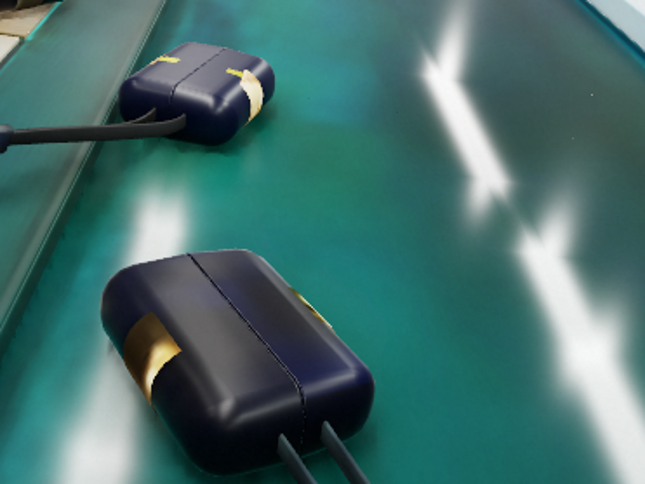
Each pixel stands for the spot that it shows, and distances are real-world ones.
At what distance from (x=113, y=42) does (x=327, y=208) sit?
21.2 cm

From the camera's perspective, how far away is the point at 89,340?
301mm

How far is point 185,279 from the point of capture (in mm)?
289

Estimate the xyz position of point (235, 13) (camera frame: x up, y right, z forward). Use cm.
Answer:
(17.1, -6.2, 68.7)

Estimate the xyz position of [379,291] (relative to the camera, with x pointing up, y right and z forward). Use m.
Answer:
(-0.020, 0.024, 0.354)

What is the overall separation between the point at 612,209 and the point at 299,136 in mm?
174

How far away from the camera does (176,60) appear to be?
0.481 metres

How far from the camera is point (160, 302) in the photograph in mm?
277

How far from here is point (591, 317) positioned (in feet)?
1.177

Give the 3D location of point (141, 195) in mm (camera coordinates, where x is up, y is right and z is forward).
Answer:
(19, -78, 399)

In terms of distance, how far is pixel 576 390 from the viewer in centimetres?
31.1

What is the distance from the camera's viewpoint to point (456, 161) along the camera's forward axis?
49.1 centimetres

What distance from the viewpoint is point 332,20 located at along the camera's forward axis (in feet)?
2.348

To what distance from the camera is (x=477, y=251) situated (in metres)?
0.397
